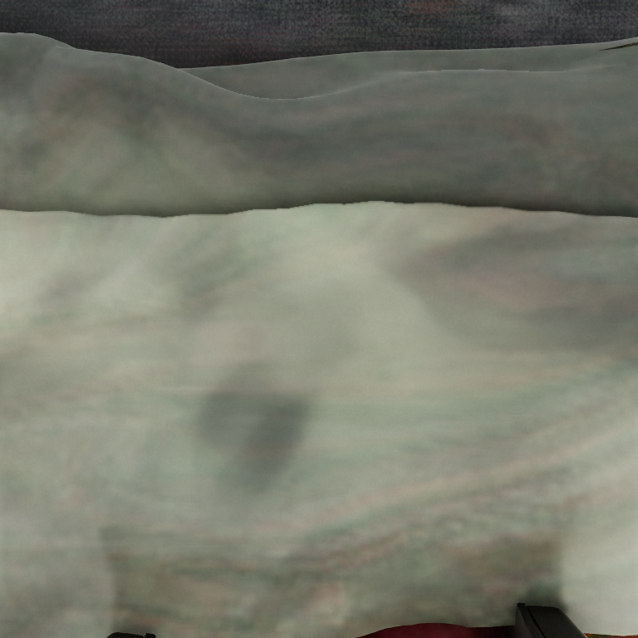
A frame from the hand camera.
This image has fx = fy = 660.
distance camera to the surface at (x=143, y=576) = 8 cm
camera depth of the surface at (x=590, y=617) = 8 cm
estimated depth of the surface at (x=549, y=300) = 7 cm
depth to the surface at (x=430, y=198) = 9 cm
depth reading for the surface at (x=350, y=296) = 8 cm
camera depth of the surface at (x=115, y=480) = 7 cm
